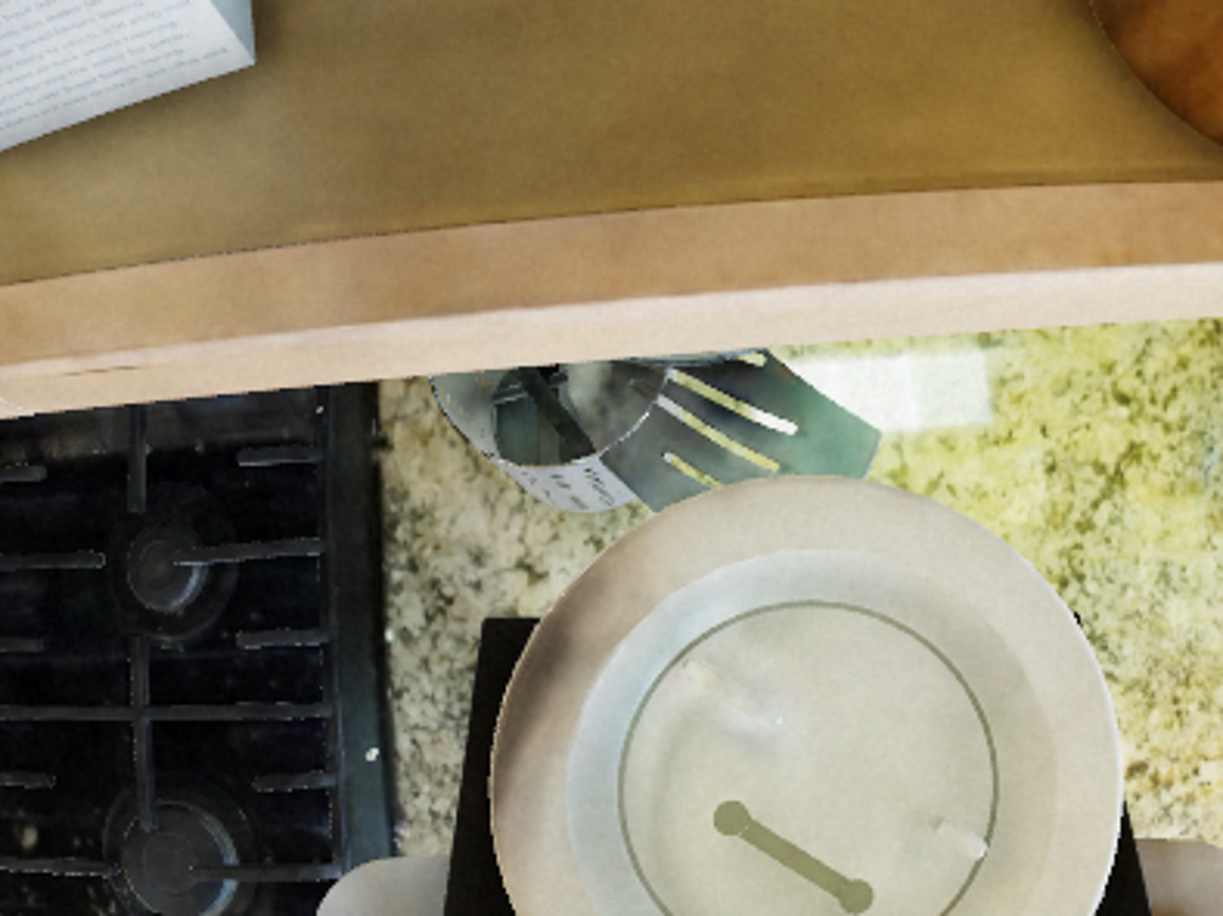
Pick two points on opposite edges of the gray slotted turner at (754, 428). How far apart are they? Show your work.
Physical size ≈ 13.4 cm
Edge pixels: (589, 437), (868, 422)
Apparent size = √((868 - 589)² + (437 - 422)²) = 279 px
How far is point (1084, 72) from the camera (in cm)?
23.8
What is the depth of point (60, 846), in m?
0.719
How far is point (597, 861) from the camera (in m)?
0.084
